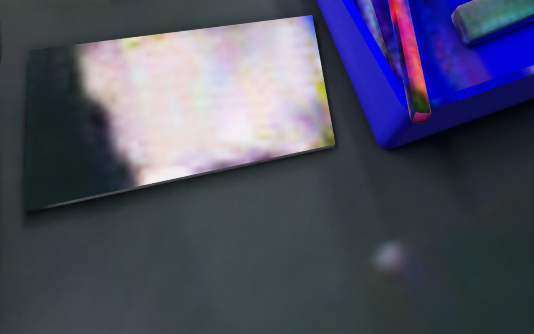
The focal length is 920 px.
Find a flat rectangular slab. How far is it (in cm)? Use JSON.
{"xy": [220, 120], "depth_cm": 35.6}
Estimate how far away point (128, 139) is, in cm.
35.2
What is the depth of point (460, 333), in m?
0.34
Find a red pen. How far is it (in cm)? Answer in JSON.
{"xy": [401, 22], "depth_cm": 32.7}
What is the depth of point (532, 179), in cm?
36.3
